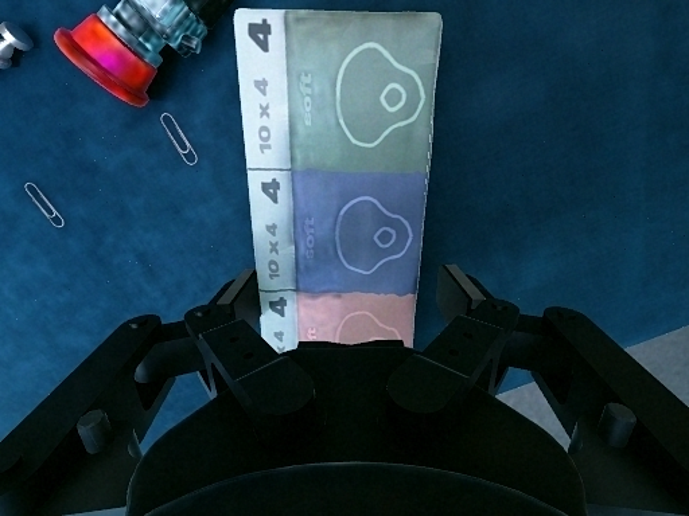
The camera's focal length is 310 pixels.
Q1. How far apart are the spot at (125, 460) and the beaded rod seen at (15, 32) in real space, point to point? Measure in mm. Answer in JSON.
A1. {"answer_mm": 202}

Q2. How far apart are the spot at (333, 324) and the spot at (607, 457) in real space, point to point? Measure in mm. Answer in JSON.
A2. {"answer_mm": 105}

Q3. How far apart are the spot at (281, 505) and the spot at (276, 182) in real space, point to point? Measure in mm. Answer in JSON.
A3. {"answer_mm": 115}

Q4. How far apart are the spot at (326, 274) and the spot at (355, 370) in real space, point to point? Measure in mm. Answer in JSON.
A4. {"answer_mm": 66}

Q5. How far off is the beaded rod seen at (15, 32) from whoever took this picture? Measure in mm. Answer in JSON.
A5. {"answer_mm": 145}

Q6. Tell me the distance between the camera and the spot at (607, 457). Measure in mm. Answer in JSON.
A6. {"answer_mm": 61}

